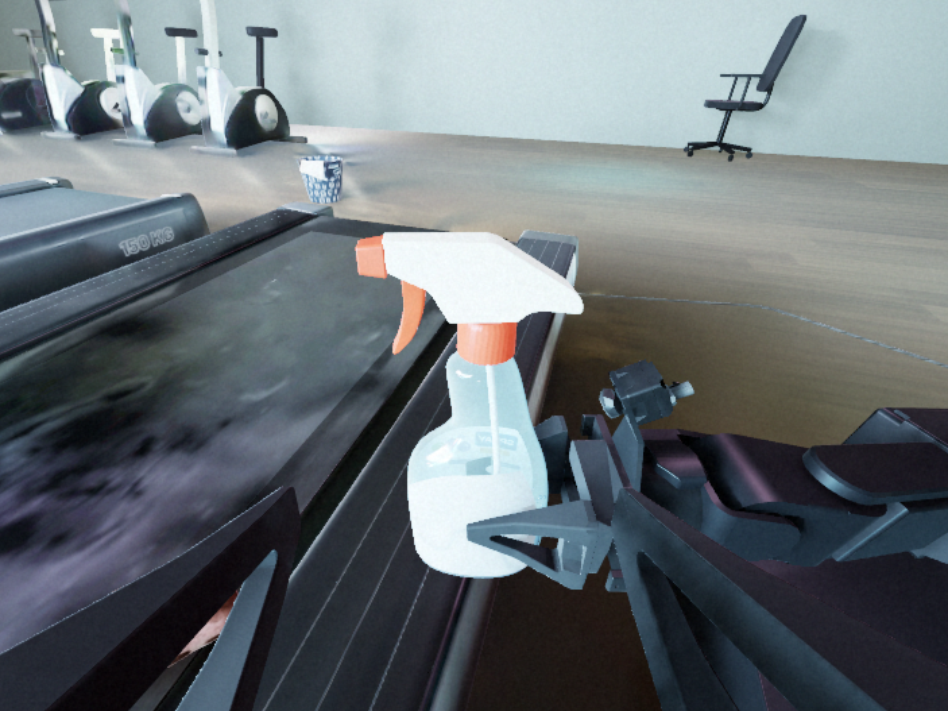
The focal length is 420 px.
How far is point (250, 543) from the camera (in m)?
0.08
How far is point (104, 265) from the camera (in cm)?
132.5
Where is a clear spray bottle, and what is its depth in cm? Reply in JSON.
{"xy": [498, 482], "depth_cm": 25.3}
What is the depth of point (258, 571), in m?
0.10
